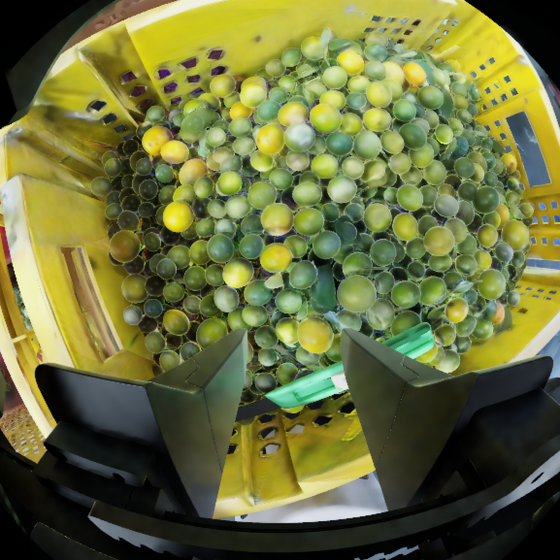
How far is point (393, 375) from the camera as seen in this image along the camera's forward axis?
0.065 m

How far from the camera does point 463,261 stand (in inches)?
7.77

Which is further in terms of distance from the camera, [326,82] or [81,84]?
[326,82]

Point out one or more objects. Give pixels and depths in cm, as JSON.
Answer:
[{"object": "yellow calamansi", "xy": [180, 210], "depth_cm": 20.8}]

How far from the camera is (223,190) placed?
0.686 feet

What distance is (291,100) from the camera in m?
0.207

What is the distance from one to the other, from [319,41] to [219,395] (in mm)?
274

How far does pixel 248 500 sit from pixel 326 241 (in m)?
0.196

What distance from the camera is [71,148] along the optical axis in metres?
0.188

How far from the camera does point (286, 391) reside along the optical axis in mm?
191

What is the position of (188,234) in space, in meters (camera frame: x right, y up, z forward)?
(-0.079, 0.039, 0.225)

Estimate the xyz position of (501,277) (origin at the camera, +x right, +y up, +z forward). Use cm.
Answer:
(19.6, 0.1, 18.6)

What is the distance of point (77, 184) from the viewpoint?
0.216 metres

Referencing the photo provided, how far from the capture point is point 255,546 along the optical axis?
22mm

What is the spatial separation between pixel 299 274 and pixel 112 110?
0.747 feet

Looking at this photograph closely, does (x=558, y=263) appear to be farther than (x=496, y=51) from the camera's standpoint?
Yes

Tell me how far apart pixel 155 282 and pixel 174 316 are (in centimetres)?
3.5

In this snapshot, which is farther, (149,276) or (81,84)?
(149,276)
